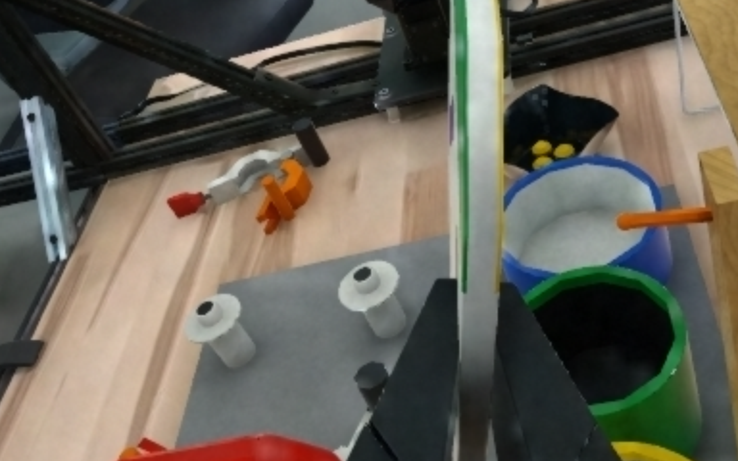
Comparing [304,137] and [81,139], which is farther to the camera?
[81,139]

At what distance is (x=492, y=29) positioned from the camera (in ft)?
0.344

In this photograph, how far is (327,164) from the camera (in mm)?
734

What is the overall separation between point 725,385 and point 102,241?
0.556 meters

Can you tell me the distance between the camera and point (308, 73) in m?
0.822

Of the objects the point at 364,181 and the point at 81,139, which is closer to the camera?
the point at 364,181

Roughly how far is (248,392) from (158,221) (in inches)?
10.35

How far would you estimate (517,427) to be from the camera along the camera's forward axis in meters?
0.112

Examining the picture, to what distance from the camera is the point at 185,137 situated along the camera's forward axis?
81.8 centimetres

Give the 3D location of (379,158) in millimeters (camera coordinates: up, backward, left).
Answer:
(62, -712, -9)

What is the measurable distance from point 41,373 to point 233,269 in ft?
0.546

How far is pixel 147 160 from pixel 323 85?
189 millimetres

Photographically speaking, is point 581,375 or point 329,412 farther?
point 329,412

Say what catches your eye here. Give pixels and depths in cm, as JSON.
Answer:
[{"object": "thin rectangular board", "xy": [481, 267], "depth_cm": 10.6}, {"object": "clamp", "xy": [229, 185], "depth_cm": 73.6}]

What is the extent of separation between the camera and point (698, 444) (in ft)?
1.358

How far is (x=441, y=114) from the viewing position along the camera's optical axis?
726mm

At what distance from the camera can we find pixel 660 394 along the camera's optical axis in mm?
365

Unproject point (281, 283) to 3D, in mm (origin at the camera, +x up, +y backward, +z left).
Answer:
(-39, -621, 64)
